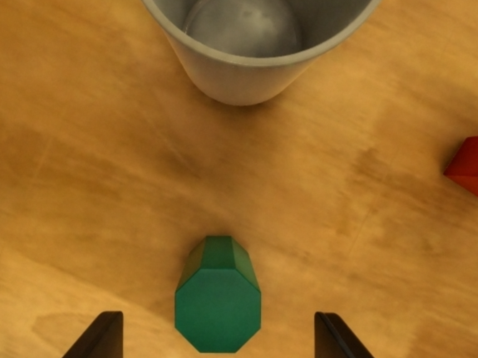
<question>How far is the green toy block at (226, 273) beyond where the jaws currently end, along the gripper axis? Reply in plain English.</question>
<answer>Moving straight along its axis, the tool tip reaches the level of the green toy block at (226, 273) after 9 millimetres.</answer>
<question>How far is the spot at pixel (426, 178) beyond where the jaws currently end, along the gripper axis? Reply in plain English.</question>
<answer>Moving straight along its axis, the tool tip reaches the level of the spot at pixel (426, 178) after 47 millimetres.</answer>
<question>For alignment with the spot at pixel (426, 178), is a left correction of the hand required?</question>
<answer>No.</answer>
